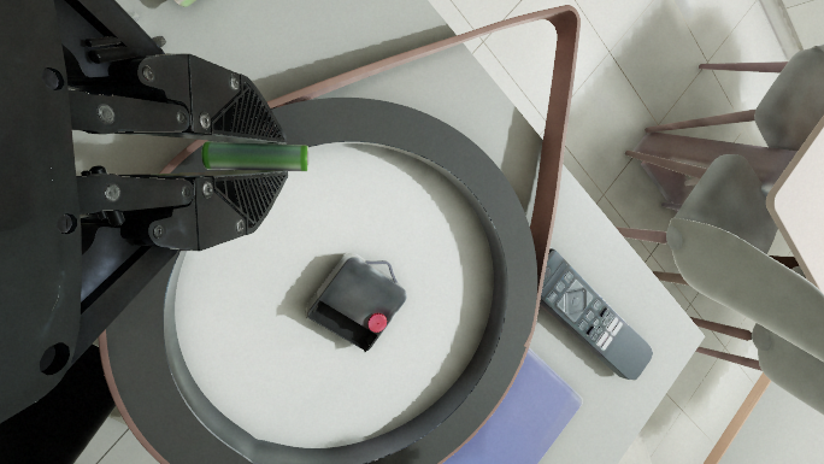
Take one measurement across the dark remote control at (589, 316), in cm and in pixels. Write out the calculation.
Actual span ≈ 4.7 cm
Edge pixels: (572, 334), (605, 301)
Span in the image = √((605 − 572)² + (334 − 301)²) = 47 px
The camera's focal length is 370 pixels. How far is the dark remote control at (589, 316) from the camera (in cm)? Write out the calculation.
Distance = focal length × actual span / span in the image = 370 × 4.7 / 47 = 37.0 cm
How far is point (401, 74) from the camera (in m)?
0.292
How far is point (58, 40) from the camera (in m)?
0.061
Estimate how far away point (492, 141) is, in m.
0.326
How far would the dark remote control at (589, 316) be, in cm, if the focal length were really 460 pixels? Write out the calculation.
Distance = focal length × actual span / span in the image = 460 × 4.7 / 47 = 46.0 cm
